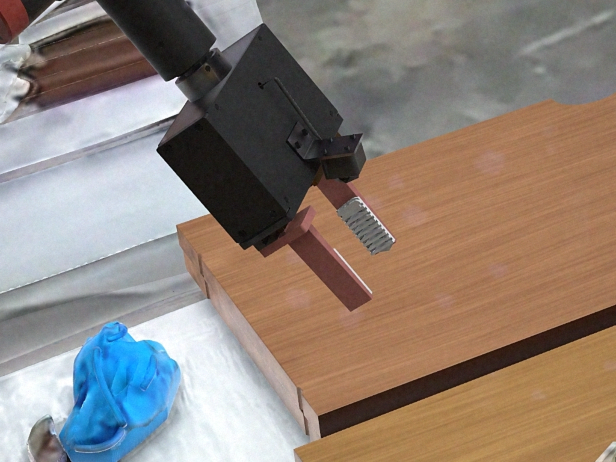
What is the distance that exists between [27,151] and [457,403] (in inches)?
44.63

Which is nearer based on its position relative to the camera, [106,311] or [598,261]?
[598,261]

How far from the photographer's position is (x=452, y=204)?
1.877 meters

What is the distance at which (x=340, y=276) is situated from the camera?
134.3cm

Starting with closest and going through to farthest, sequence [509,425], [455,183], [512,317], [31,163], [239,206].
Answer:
[239,206]
[509,425]
[512,317]
[455,183]
[31,163]

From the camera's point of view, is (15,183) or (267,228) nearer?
(267,228)

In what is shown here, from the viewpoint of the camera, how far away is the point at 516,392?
165.1 centimetres

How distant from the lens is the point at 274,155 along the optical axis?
1314 millimetres

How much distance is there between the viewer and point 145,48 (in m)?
1.316

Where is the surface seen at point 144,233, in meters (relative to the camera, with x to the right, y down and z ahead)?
(-0.214, 0.003, 2.710)

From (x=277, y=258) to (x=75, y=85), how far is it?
937 millimetres

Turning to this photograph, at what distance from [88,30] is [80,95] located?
9.4cm

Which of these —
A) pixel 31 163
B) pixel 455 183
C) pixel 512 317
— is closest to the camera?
pixel 512 317

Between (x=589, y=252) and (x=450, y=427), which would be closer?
(x=450, y=427)

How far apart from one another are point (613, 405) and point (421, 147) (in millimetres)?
422

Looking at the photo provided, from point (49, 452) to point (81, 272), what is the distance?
1063 millimetres

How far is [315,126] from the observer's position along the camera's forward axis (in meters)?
1.374

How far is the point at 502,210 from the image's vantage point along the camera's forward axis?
186.2 cm

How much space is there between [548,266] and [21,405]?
472mm

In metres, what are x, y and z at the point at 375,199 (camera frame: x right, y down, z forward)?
(0.062, -0.029, 1.898)

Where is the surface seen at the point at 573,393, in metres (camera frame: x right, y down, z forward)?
(0.211, 0.129, 1.643)

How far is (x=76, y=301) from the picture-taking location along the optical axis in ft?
9.064

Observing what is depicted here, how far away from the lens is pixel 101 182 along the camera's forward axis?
2.695 meters
